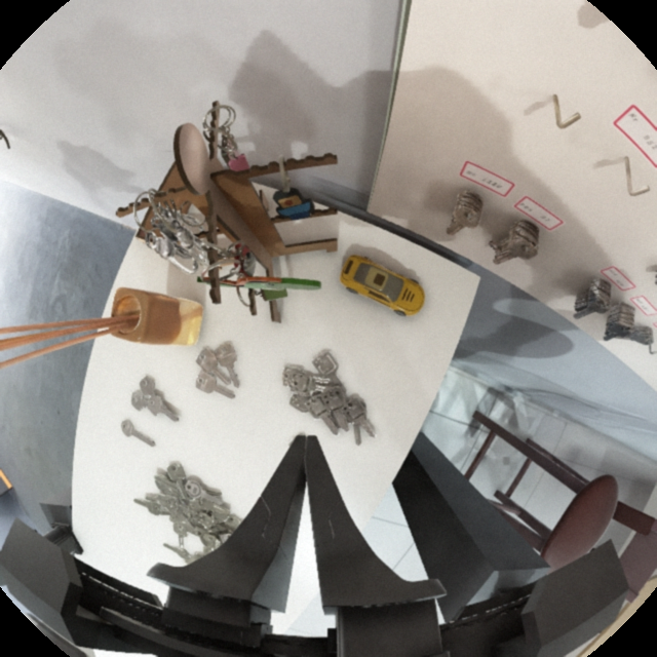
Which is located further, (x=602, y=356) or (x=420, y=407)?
(x=602, y=356)

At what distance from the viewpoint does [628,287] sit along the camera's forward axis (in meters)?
0.140

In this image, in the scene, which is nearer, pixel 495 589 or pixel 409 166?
pixel 409 166

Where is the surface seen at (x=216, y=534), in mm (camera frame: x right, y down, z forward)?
(-136, 250, 269)

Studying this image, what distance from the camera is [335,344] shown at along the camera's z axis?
28.0cm

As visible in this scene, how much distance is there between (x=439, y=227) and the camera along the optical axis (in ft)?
0.779

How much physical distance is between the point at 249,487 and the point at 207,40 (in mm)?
405

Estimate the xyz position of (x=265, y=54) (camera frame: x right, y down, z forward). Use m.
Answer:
(-0.041, -0.178, 0.124)

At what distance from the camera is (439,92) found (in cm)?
10.3

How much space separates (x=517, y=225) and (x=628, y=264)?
0.312 feet

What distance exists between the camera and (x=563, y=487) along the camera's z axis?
106.2 centimetres

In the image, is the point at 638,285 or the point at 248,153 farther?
the point at 248,153

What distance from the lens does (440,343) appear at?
0.276 meters

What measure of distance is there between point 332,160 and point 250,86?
0.122 metres

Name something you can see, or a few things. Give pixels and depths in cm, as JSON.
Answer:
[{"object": "wooden keychain stand", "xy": [224, 207], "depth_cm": 14.5}, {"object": "stool", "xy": [576, 534], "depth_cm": 41.8}, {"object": "key blanks", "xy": [593, 293], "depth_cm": 16.2}, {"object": "reed diffuser bottle", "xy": [161, 314], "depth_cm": 20.8}, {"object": "silver keychains", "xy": [172, 226], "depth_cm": 14.7}]

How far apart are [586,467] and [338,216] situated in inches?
75.94

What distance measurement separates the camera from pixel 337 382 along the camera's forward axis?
0.275m

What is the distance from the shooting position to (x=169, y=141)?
281 mm
